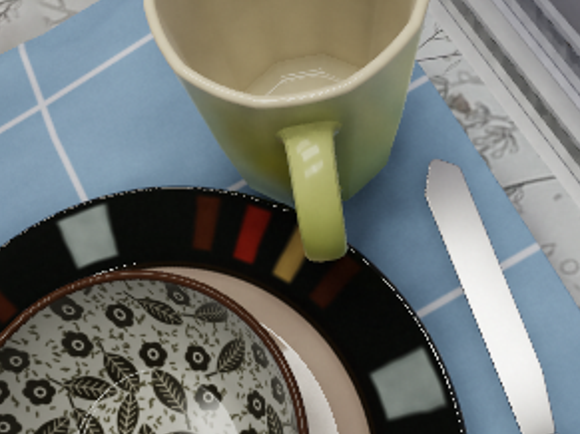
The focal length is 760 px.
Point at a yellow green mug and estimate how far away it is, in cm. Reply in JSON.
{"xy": [309, 86], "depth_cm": 32.1}
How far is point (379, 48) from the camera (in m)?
0.287
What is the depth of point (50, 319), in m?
0.267
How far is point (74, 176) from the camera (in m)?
0.338
